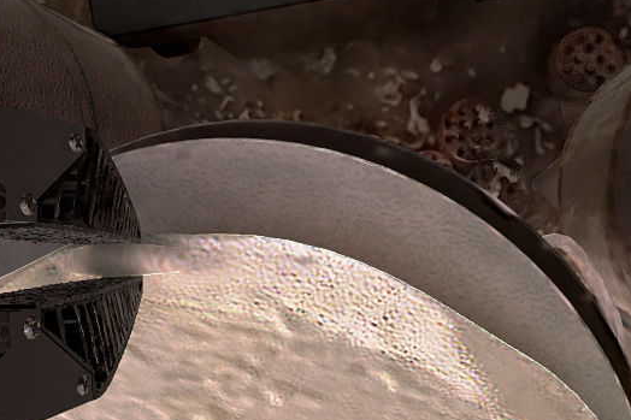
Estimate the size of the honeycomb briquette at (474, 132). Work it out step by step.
Actual size ≈ 10.5 cm
Edge pixels: (474, 96), (474, 162)
Size in pixels = 162 − 96 = 66 px
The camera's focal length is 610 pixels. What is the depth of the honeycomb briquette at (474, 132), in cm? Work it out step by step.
Depth = focal length × actual size / size in pixels = 610 × 10.5 / 66 = 97.0 cm
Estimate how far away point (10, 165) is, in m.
0.121
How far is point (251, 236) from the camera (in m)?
0.212
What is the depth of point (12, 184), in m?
0.122
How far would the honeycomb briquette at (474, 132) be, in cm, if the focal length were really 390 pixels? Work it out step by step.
Depth = focal length × actual size / size in pixels = 390 × 10.5 / 66 = 62.0 cm
